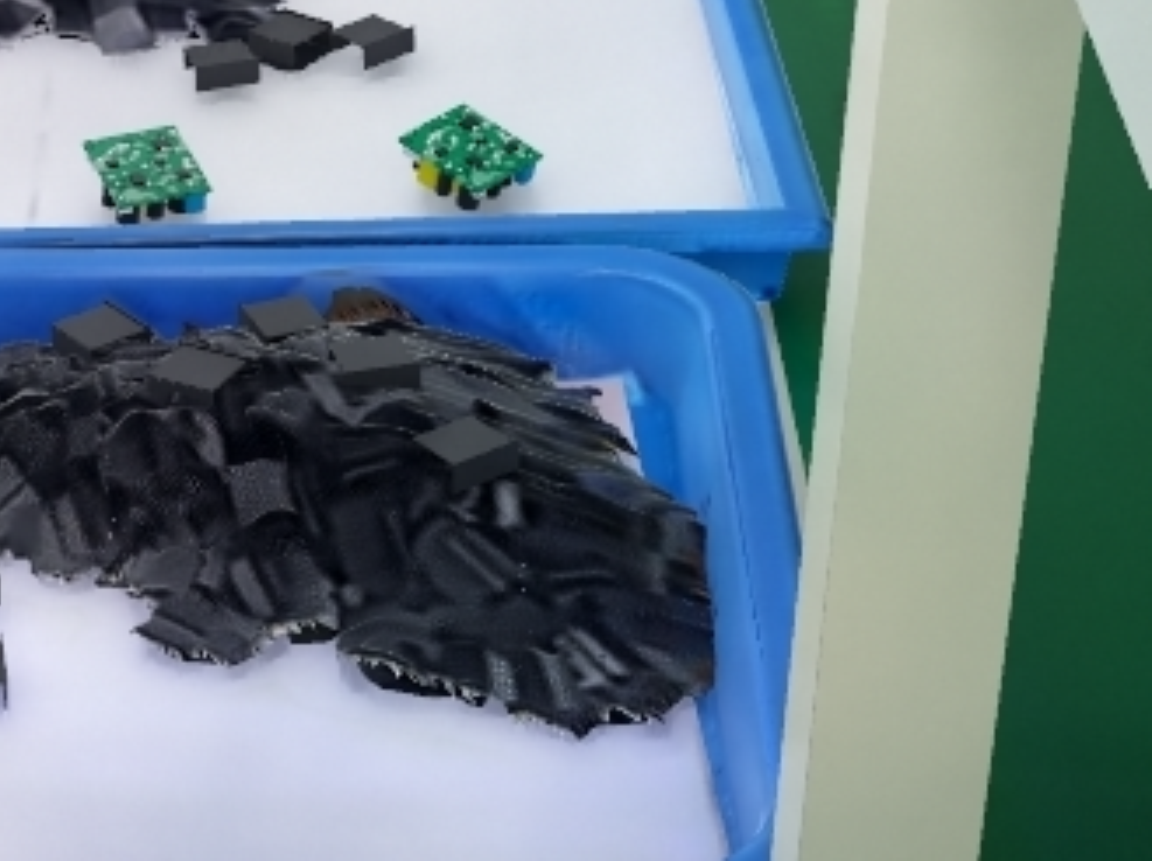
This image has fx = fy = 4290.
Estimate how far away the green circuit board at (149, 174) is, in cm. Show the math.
Real span ≈ 3.3 cm
Edges: (101, 183), (199, 166)
Apparent span = √((199 − 101)² + (183 − 166)²) = 99 px
Depth = focal length × real span ÷ apparent span = 4290 × 3.3 ÷ 99 = 143.0 cm
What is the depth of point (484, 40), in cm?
151.5
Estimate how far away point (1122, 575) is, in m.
1.205
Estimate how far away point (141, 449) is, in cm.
120.8
